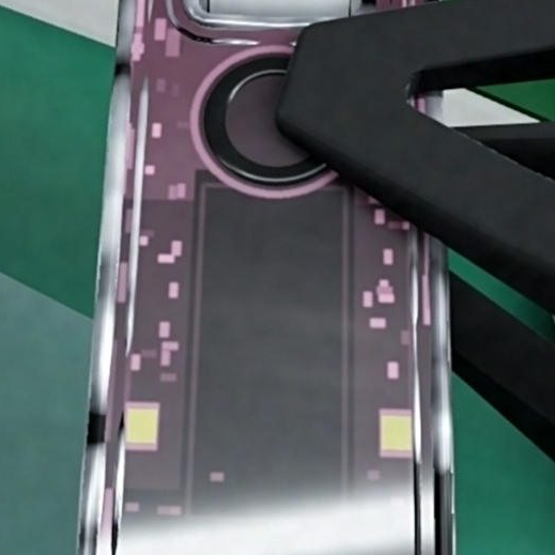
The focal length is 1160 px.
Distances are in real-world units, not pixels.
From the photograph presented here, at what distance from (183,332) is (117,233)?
0.048 ft

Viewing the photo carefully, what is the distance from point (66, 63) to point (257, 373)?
21.0 cm

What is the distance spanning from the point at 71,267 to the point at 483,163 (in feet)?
0.572

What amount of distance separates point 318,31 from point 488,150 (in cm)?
2.7

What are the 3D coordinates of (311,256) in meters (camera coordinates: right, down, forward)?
(0.004, -0.002, 0.136)

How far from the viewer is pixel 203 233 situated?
0.137 meters

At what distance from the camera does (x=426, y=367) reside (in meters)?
0.131

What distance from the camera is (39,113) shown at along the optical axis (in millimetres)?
306

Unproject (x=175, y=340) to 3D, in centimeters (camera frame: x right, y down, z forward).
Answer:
(-1.2, 0.7, 13.2)

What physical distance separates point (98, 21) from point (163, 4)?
0.195 metres

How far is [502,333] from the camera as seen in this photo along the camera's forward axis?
16.2cm

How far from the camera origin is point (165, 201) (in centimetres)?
13.8

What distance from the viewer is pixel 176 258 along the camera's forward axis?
13.6 cm

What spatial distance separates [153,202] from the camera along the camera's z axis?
5.44 inches

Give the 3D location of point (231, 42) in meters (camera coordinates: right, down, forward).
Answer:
(-0.006, -0.029, 0.146)

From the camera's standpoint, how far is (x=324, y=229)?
137 millimetres

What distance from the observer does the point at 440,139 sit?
0.134m

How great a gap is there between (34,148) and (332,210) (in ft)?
0.582
